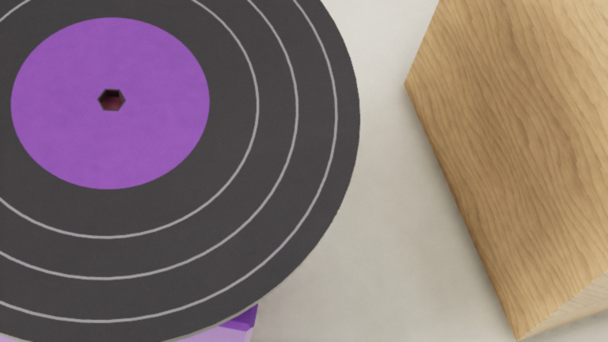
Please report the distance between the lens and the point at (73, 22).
about 11.5 inches

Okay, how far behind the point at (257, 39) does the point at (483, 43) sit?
about 5.0 inches

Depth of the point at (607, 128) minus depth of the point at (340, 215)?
about -5.7 inches

